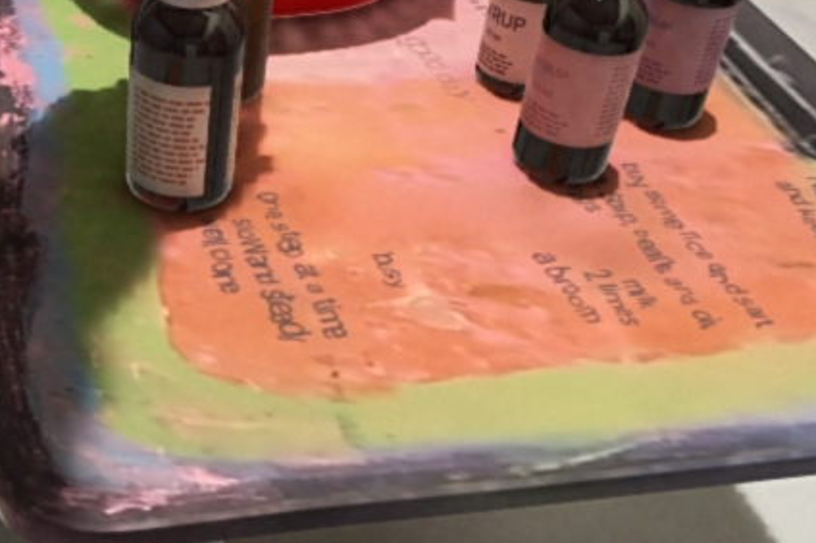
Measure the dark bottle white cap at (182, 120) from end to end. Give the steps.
Physical size ≈ 8.2 cm
Endpoints: (177, 211), (189, 8)
Apparent size = √((189 − 177)² + (211 − 8)²) = 203 px
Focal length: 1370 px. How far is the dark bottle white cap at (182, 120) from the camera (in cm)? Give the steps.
Distance = focal length × physical size / apparent size = 1370 × 8.2 / 203 = 55.3 cm
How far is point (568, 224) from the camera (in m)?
0.567
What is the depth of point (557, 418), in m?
0.477
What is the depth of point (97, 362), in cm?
48.2
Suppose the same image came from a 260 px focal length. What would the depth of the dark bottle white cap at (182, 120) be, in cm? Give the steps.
Distance = focal length × physical size / apparent size = 260 × 8.2 / 203 = 10.5 cm
